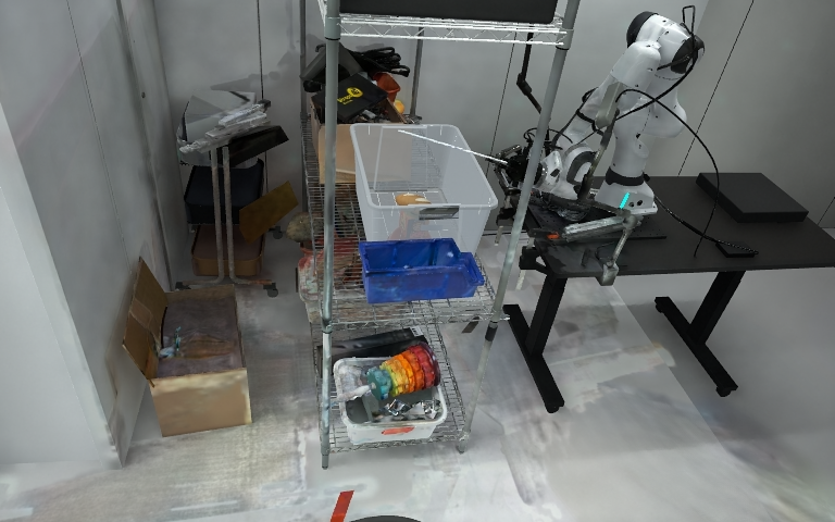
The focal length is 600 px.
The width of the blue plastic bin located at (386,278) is 0.18 m.
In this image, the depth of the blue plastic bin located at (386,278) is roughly 1.70 m.
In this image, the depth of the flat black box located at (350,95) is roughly 2.27 m.
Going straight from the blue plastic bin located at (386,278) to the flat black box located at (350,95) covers 0.90 m.
